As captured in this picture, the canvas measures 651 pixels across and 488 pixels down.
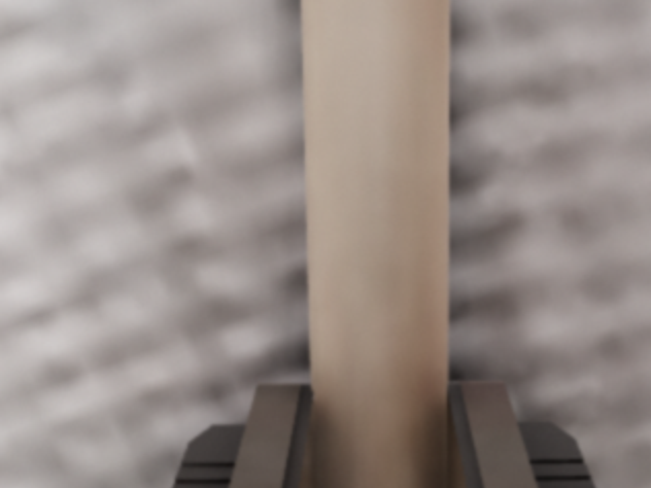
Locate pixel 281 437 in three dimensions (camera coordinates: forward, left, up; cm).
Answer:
(13.7, 0.5, -2.0)

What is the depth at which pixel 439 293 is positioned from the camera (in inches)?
5.69

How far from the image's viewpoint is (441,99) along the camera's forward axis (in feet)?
0.457

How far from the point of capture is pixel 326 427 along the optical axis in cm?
14.8

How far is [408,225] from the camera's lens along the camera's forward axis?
13.9 cm

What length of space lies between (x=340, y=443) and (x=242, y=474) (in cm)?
2.0

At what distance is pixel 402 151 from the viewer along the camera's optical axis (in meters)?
0.137

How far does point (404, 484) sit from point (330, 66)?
0.046 meters

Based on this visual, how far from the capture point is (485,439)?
13.6 cm

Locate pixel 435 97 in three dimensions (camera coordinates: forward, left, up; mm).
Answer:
(138, -11, 15)

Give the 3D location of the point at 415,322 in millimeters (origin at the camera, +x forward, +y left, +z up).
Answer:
(143, -10, -8)

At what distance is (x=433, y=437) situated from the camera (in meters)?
0.148

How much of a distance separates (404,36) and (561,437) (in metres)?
0.047

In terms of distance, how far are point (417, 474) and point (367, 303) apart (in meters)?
0.021

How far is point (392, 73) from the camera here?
13.5cm

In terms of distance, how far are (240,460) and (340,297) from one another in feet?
0.069

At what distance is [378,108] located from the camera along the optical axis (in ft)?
0.446
